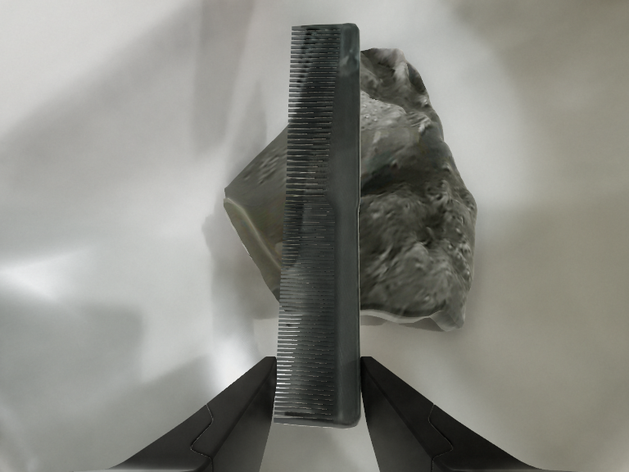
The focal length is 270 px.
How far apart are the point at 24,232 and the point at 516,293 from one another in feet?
0.822

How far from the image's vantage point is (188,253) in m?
0.181

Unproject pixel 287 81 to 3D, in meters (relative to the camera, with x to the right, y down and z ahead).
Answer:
(-0.019, -0.104, 0.183)

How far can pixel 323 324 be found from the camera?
103mm

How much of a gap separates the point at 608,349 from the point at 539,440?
0.179 ft

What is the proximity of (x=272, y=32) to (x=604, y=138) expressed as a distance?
0.701 ft

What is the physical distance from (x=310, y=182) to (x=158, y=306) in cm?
11.2

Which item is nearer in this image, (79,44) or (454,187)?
(79,44)

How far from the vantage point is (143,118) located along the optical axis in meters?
0.124

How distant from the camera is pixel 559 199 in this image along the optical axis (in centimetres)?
18.1

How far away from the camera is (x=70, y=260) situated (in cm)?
12.3

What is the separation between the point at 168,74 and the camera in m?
0.117

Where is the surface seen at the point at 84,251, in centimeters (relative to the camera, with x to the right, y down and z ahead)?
(-11.0, 0.8, 13.0)

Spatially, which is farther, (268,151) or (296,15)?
(268,151)

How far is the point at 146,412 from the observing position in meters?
0.115

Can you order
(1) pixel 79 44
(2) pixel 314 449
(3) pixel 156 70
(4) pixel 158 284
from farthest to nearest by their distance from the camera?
(4) pixel 158 284 > (2) pixel 314 449 > (3) pixel 156 70 > (1) pixel 79 44

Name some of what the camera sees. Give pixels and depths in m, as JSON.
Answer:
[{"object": "long black comb", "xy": [327, 157], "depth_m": 0.116}]

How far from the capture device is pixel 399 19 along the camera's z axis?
213mm
